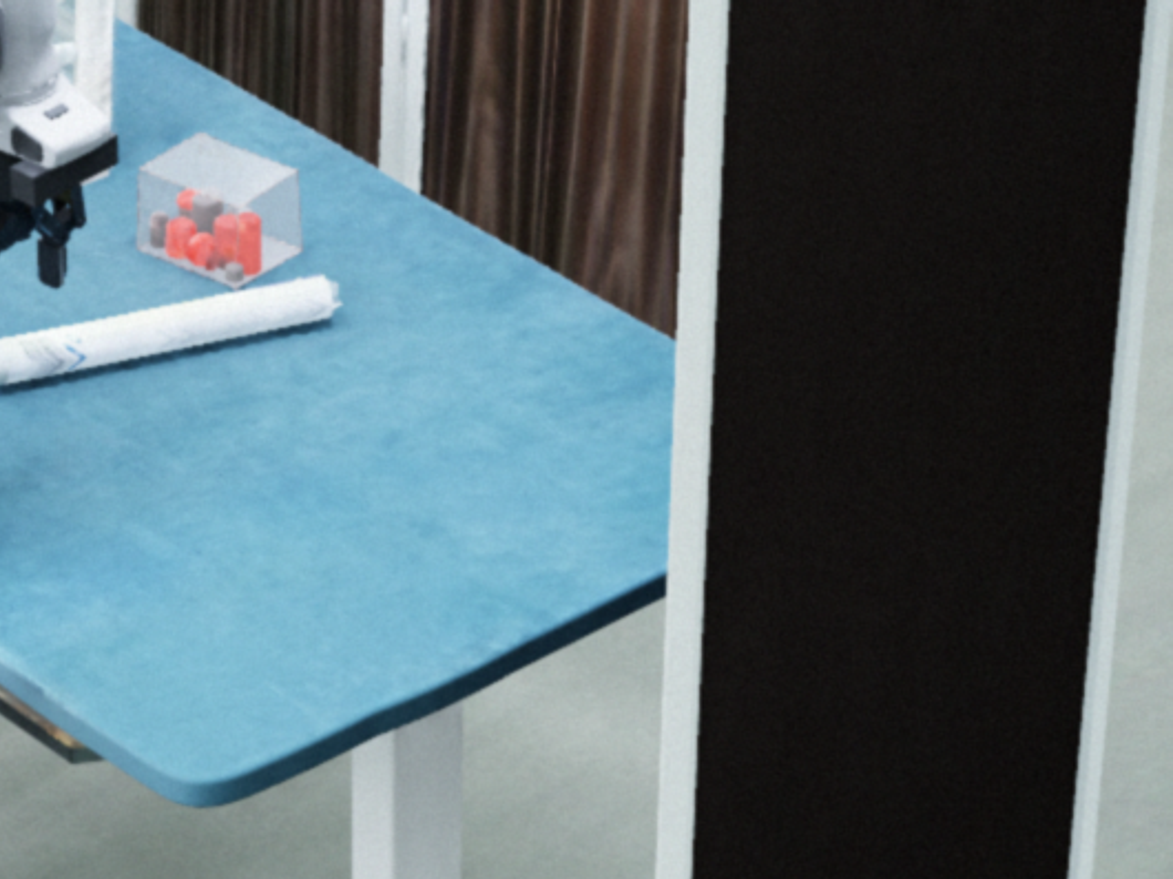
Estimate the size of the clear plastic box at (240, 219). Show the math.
Real size ~ 14.9 cm
Opposite edges: (139, 180), (303, 243)
Apparent size = sqrt((303 - 139)**2 + (243 - 180)**2) = 176 px
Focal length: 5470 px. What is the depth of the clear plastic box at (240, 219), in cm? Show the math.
Distance from the camera = focal length * real size / apparent size = 5470 * 14.9 / 176 = 463.1 cm
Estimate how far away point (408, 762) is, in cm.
438.8
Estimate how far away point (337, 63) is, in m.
5.202
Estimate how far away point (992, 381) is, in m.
3.648
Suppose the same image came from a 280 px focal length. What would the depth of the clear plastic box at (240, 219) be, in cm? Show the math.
Distance from the camera = focal length * real size / apparent size = 280 * 14.9 / 176 = 23.7 cm
